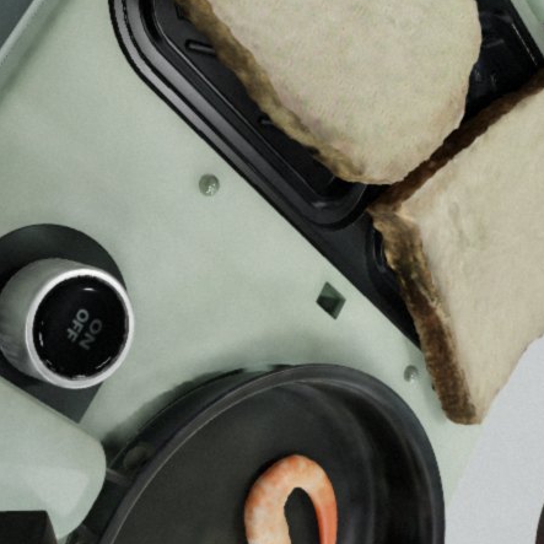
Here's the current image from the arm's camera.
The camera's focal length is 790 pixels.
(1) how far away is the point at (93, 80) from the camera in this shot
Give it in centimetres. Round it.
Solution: 22 cm.
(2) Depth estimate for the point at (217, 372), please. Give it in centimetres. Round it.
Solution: 25 cm.
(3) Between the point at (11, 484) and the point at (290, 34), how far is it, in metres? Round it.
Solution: 0.15 m.
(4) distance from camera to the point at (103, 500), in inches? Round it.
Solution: 9 in.
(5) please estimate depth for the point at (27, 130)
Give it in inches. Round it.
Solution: 8 in.
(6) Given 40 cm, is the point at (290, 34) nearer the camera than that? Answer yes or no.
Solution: Yes.
